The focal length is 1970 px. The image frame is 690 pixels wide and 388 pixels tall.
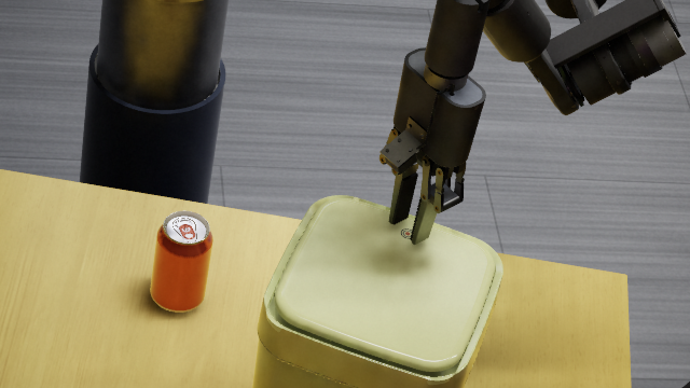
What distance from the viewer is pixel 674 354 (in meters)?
3.44

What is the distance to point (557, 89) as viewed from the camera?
2.03 meters

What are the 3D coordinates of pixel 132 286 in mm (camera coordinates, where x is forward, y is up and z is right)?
(2321, -109, -251)

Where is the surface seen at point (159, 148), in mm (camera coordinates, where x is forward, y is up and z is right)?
(2555, 59, -241)

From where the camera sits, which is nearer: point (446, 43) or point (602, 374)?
point (446, 43)

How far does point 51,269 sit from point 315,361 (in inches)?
20.16

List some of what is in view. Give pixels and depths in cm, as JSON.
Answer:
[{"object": "orange pop can", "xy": [185, 275], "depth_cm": 225.2}]

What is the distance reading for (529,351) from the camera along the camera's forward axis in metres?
2.34

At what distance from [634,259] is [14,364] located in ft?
5.45

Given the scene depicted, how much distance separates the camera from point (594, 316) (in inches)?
94.61

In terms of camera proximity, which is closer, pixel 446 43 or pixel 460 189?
pixel 446 43

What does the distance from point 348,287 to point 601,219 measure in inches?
69.78

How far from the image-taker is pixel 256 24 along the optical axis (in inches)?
154.81

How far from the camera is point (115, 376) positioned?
7.270 feet

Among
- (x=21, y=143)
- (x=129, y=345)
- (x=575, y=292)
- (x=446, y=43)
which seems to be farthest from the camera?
(x=21, y=143)

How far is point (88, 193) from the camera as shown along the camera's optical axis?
2424 millimetres

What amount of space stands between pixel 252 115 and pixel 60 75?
0.37 meters

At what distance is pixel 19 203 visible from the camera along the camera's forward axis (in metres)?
2.39
